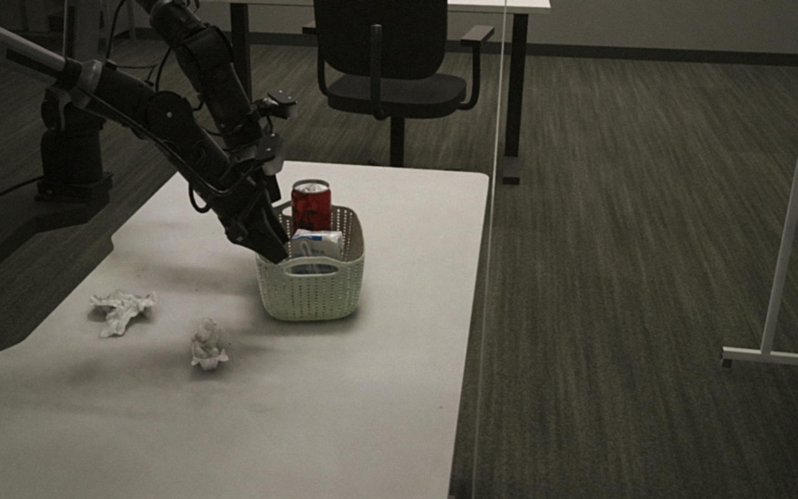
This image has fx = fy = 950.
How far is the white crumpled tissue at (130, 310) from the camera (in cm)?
121.7
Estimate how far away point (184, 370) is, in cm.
116.7
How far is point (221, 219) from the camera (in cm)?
116.1
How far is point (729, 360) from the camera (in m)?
2.61
